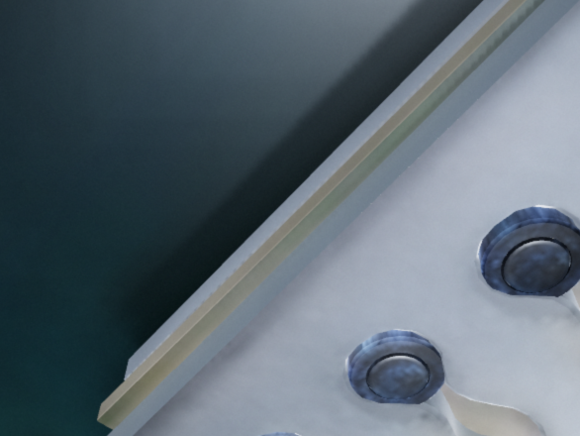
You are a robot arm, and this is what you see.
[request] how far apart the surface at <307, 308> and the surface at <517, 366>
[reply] Roughly 1.1 inches.
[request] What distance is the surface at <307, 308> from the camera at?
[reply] Roughly 4.1 inches.
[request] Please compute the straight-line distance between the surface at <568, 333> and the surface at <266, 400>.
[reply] Roughly 1.5 inches.
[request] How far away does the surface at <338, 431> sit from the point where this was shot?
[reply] Roughly 4.5 inches.
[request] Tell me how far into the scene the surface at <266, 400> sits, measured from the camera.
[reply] Roughly 4.4 inches.
